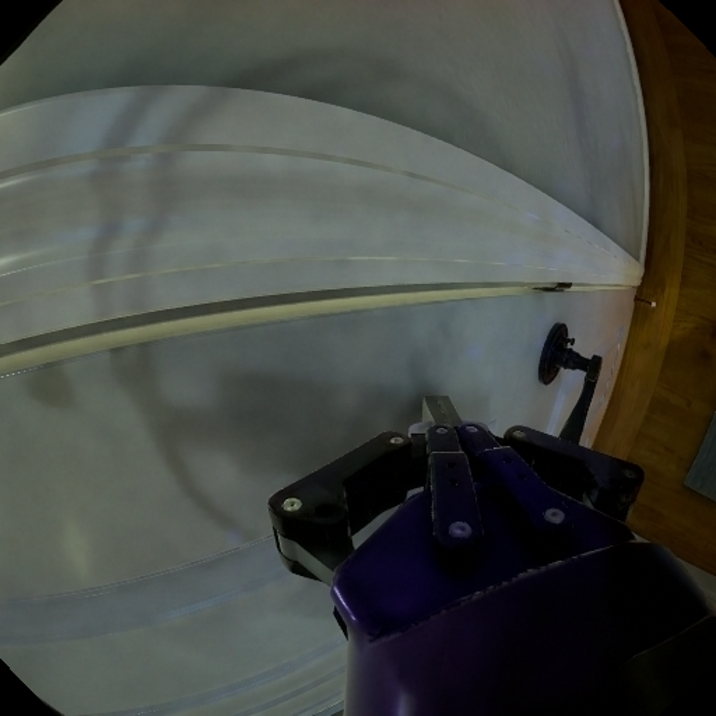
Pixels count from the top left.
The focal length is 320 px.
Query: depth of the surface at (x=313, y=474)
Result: ~9.4 centimetres
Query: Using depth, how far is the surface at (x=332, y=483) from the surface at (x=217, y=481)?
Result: ~5.2 centimetres
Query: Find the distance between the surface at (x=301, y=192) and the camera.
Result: ~8.8 centimetres
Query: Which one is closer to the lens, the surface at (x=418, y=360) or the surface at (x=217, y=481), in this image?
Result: the surface at (x=217, y=481)
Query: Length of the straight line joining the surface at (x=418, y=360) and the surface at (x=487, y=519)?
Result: ~9.4 centimetres
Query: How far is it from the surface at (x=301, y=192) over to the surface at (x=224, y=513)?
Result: ~12.5 centimetres
